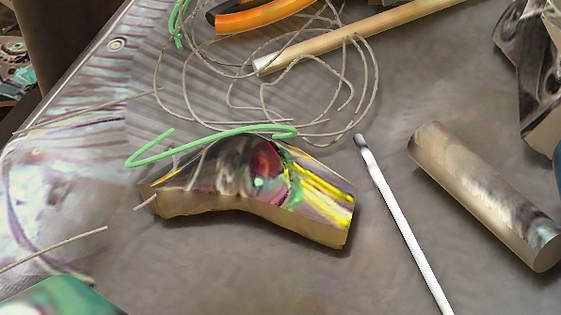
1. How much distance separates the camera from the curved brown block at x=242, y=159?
84 cm
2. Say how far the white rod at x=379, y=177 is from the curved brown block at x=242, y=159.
10 cm
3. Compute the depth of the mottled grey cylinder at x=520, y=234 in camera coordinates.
76 cm
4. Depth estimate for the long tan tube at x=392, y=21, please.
95 cm
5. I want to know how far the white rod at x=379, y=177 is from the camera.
84 cm
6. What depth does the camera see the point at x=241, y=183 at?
83 cm
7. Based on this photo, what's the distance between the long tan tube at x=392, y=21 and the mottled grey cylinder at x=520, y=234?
26 cm
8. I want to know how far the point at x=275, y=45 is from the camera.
96 cm
